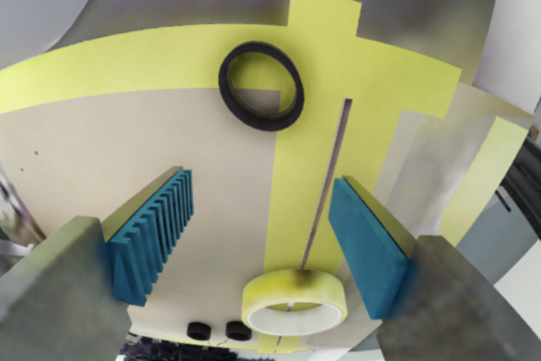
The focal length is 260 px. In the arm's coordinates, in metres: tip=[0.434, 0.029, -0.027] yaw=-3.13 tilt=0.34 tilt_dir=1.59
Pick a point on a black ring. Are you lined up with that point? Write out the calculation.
Black ring: at (257, 46)
Spot straight below the gripper: (264, 139)
Error right in the picture: about -0.004 m
Error up in the picture: about 0.044 m
Picture right, in the arm's axes = (cos(yaw), sin(yaw)) = (cos(-3.13), sin(-3.13)) = (-1.000, -0.012)
Picture up, in the arm's axes = (-sin(yaw), cos(yaw)) = (0.012, -1.000)
Move = error right * picture right + error up * picture up = -0.004 * (-1.000, -0.012) + 0.044 * (0.012, -1.000) = (0.005, -0.044) m
Target = tip + move = (0.434, 0.029) + (0.005, -0.044) = (0.439, -0.015) m
Length of the move = sqrt(0.005^2 + (-0.044)^2) = 0.044 m
Lined up (within 0.02 m)? 0.044 >= 0.02, so no
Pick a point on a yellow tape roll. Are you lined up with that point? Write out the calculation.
Yellow tape roll: at (267, 321)
Spot straight below the gripper: (264, 139)
Error right in the picture: about 0.011 m
Error up in the picture: about -0.177 m
Picture right, in the arm's axes = (cos(yaw), sin(yaw)) = (cos(-3.13), sin(-3.13)) = (-1.000, -0.012)
Picture up, in the arm's axes = (-sin(yaw), cos(yaw)) = (0.012, -1.000)
Move = error right * picture right + error up * picture up = 0.011 * (-1.000, -0.012) + (-0.177) * (0.012, -1.000) = (-0.013, 0.177) m
Target = tip + move = (0.434, 0.029) + (-0.013, 0.177) = (0.421, 0.206) m
Length of the move = sqrt((-0.013)^2 + 0.177^2) = 0.177 m
Lined up (within 0.02 m)? 0.177 >= 0.02, so no
